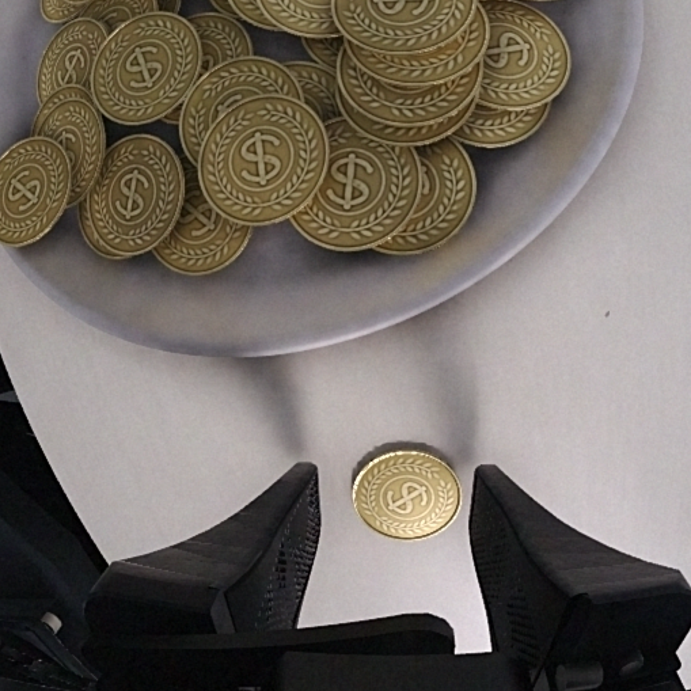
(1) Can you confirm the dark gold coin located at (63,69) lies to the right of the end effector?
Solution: nope
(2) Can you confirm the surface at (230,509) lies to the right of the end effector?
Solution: nope
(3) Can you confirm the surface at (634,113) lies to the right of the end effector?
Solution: yep
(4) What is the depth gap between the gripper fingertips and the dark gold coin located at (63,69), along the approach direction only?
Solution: 0.6 cm along the approach axis.
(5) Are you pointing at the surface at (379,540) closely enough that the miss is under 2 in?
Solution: yep
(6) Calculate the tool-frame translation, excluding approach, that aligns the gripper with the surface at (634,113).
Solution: Go 6.4 cm right and 10.8 cm up.
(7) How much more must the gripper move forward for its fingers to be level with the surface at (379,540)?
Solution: Estimated 1.3 cm.
